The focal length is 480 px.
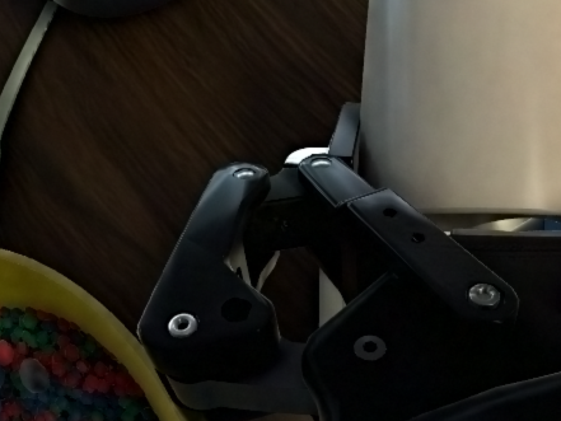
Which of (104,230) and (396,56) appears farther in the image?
(104,230)

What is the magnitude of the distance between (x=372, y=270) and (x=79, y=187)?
0.187 meters

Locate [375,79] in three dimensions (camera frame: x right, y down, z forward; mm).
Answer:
(26, -37, 129)

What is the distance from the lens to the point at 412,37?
11.7 cm

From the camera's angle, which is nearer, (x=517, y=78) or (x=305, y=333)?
(x=517, y=78)

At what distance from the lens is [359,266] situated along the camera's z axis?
4.00 inches

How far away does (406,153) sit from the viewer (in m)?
0.115

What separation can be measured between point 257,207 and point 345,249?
23mm

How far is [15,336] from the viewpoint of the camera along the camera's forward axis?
18.2 centimetres

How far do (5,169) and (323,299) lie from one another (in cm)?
18.4

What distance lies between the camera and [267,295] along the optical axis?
23.0 centimetres

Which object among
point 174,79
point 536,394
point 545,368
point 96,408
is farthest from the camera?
point 174,79

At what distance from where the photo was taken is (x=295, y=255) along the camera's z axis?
238 millimetres

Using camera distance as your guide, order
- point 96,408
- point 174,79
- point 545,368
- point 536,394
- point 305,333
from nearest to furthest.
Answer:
point 536,394 < point 545,368 < point 96,408 < point 305,333 < point 174,79

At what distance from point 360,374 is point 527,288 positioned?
0.036m

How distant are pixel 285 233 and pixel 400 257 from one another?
4.4 cm

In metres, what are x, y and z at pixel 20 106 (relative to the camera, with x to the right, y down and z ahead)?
(-0.155, -0.053, 0.251)

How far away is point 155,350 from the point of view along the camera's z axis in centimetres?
7.6

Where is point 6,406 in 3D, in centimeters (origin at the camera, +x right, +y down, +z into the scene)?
(-12.0, 8.3, 17.2)

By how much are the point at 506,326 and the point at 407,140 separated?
0.060 meters

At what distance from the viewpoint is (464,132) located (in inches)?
4.12

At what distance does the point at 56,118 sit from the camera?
0.821ft

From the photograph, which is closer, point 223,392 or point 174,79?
point 223,392
